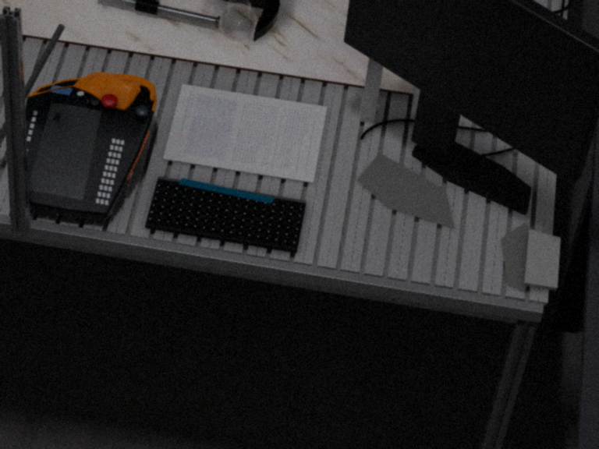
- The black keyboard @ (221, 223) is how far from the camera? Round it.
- 12 ft or so.
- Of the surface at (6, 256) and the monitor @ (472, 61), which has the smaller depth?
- The monitor @ (472, 61), by the look of it.
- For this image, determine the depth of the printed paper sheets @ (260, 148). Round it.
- I'd say 12 ft.
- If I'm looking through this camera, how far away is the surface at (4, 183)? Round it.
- The camera is 12 ft from the surface at (4, 183).
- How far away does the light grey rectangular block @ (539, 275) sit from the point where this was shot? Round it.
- I'd estimate 12 ft.
